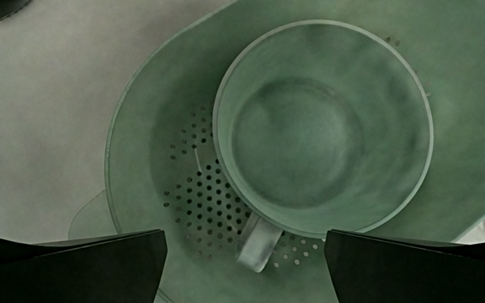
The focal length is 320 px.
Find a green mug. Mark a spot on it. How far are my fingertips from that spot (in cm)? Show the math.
Where the fingertips would meet: pixel (245, 239), depth ≈ 12.2 cm
Green mug: pixel (365, 125), depth ≈ 25.1 cm
Ahead = object depth − fingertip depth = 25.1 − 12.2 = 12.9 cm
Right of the fingertips ≈ 9.6 cm
Down from the fingertips ≈ -5.4 cm
Distance = √(ahead² + right² + down²) = √(12.9² + 9.6² + (-5.4)²) = 17.0 cm
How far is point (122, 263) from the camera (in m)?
0.081
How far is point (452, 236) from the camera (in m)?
0.172
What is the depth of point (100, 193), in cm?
16.4
